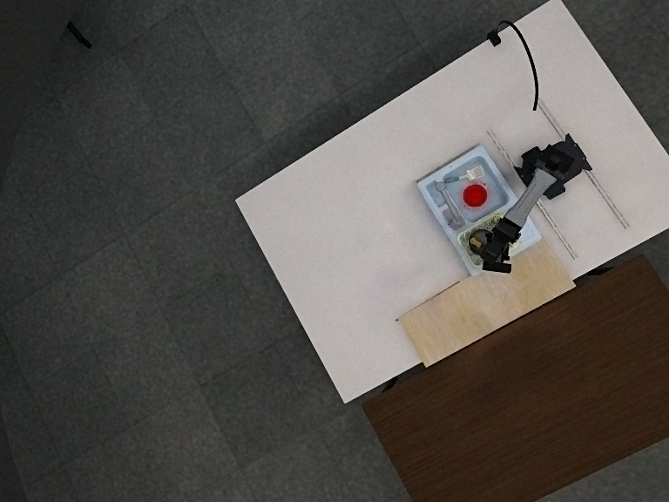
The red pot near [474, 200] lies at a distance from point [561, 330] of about 0.58 meters.
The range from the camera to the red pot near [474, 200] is 2.07 meters.
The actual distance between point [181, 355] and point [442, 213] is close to 1.83 meters.
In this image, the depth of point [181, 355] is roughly 3.12 meters.
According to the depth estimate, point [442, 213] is 2.03 meters from the camera.
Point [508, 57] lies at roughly 2.11 meters from the camera.
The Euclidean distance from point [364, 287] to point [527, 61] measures 1.07 meters.
